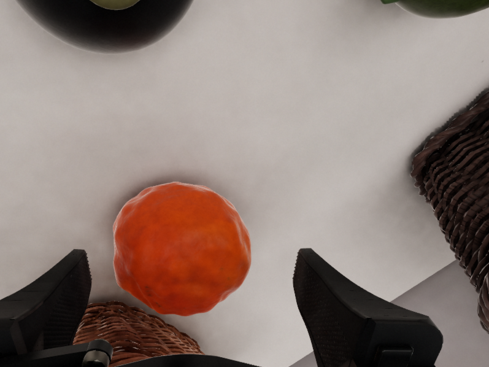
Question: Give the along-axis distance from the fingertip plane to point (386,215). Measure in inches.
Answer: 4.1 inches.

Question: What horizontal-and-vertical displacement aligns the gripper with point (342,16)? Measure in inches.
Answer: Right by 2.8 inches, then up by 4.2 inches.

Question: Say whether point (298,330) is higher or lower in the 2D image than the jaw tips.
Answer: Lower.

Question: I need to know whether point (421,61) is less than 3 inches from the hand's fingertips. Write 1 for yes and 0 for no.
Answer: 0

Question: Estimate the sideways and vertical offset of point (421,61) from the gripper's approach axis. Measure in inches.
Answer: Right by 4.9 inches, then up by 3.3 inches.

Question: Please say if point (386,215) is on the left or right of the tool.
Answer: Right.

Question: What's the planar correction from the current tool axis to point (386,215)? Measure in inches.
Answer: Right by 5.9 inches, then down by 1.0 inches.

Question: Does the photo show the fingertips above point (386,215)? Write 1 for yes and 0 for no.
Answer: 0.

